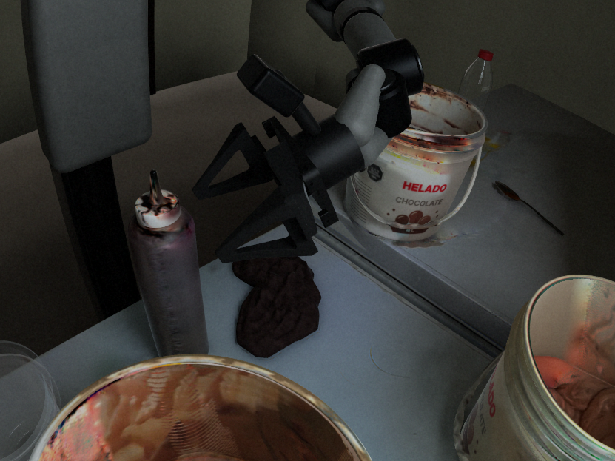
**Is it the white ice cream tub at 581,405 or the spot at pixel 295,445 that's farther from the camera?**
The farther one is the white ice cream tub at 581,405.

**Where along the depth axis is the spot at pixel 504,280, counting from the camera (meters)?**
0.589 metres.

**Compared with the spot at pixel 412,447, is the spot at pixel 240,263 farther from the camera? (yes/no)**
yes

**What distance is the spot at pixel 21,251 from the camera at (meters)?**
Looks like 1.678 metres.

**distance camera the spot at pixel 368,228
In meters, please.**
Somewhere near 0.640 metres.

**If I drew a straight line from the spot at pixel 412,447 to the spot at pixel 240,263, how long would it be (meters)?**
~0.322 metres

